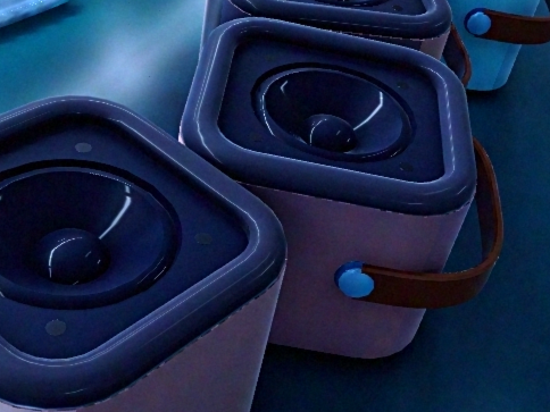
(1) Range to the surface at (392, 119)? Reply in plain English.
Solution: I'd say 27.1 cm.
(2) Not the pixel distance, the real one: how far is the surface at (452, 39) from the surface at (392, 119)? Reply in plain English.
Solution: Estimated: 10.7 cm.
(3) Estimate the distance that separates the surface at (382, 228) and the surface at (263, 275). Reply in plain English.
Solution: About 4.9 cm, straight-line.
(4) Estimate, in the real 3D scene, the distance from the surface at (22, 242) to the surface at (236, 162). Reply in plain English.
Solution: approx 5.8 cm
